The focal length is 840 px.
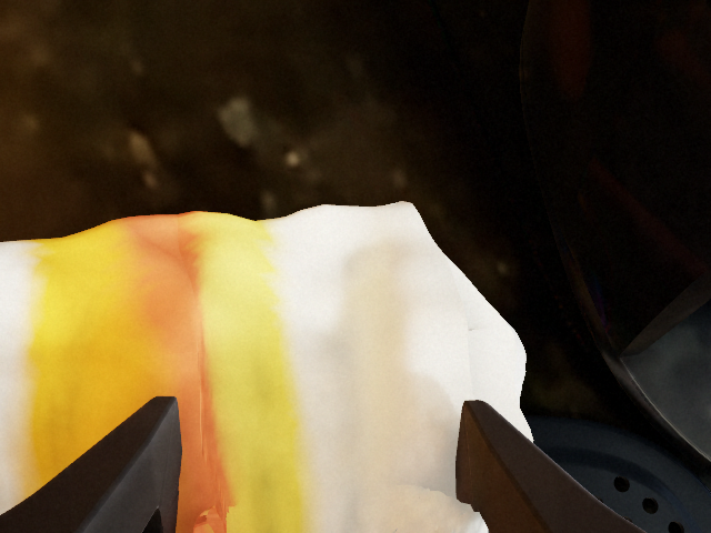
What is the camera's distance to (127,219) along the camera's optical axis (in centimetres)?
14.9

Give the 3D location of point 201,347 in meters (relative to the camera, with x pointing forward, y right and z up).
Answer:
(0.124, -0.023, -0.012)

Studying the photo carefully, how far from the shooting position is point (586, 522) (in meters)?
0.074

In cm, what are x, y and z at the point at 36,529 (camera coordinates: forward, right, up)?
(7.1, -2.7, -2.2)

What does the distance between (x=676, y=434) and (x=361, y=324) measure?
0.131 metres

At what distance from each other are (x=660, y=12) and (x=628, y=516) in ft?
0.456

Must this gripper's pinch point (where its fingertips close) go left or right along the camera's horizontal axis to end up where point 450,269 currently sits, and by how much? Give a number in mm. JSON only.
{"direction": "right", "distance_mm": 20}

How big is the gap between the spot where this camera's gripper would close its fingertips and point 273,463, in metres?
0.022

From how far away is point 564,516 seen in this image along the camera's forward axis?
0.248ft

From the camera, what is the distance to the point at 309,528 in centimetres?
12.9

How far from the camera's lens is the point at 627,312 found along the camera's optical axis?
0.221 metres

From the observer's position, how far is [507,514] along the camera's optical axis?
0.086m

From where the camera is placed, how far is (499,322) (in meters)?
0.138

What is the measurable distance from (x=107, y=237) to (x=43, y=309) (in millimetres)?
17

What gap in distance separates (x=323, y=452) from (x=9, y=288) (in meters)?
0.055

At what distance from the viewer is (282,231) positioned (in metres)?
0.155

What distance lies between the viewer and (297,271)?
15.0cm

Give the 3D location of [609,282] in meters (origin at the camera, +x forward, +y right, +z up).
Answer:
(0.227, 0.068, -0.004)

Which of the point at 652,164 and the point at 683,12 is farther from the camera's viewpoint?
the point at 652,164

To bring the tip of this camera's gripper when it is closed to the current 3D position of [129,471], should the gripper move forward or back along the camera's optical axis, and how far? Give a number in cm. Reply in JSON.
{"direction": "back", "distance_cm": 2.9}

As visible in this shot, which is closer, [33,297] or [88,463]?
[88,463]

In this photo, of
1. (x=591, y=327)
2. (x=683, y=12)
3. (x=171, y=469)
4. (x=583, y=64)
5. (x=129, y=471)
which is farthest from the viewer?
(x=591, y=327)

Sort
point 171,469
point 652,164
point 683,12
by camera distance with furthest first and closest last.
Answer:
point 652,164
point 683,12
point 171,469

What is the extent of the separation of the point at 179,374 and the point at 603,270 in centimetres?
14.5

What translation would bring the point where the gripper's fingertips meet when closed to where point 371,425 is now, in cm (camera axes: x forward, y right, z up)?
(1.6, 0.7, -0.2)

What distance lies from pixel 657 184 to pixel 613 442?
3.57 inches
